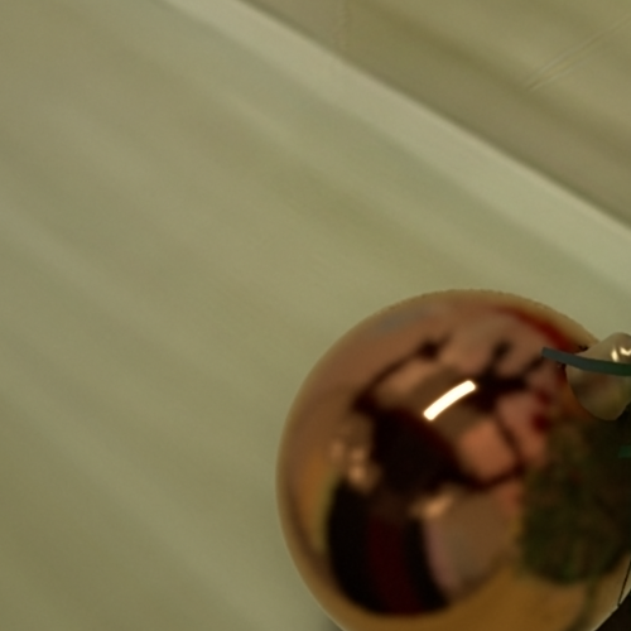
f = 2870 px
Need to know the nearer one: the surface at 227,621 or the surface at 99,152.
the surface at 227,621

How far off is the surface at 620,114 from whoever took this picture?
43.9 cm

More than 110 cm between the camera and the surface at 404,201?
no

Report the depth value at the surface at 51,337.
44.8 cm

